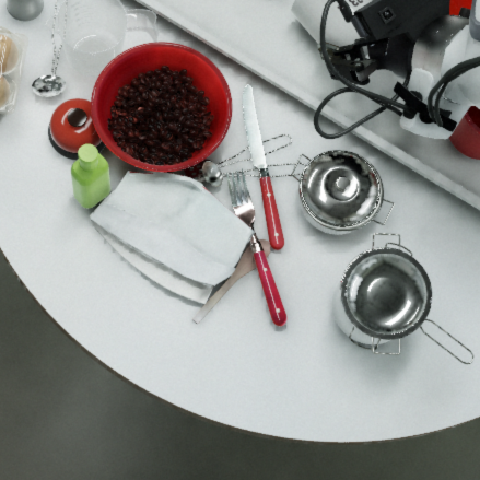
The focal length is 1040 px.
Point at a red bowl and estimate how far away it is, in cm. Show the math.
Location: (151, 59)
Edge pixels: (90, 106), (232, 106)
Size in pixels = 232 − 90 = 142 px
Real size ≈ 16.4 cm
Depth = focal length × real size / size in pixels = 1040 × 16.4 / 142 = 120.1 cm
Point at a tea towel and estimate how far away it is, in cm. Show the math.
Location: (194, 258)
Edge pixels: (119, 183), (228, 277)
Size in pixels = √((228 − 119)² + (277 − 183)²) = 144 px
Real size ≈ 16.7 cm
Depth = focal length × real size / size in pixels = 1040 × 16.7 / 144 = 120.6 cm
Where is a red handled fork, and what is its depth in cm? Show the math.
Location: (279, 315)
Edge pixels: (252, 237), (282, 325)
Size in pixels = √((282 − 252)² + (325 − 237)²) = 93 px
Real size ≈ 11.0 cm
Depth = focal length × real size / size in pixels = 1040 × 11.0 / 93 = 123.0 cm
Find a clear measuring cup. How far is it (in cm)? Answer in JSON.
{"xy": [105, 20], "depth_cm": 125.0}
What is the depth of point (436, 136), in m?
1.133
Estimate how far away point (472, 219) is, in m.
1.247
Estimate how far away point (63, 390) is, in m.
1.874
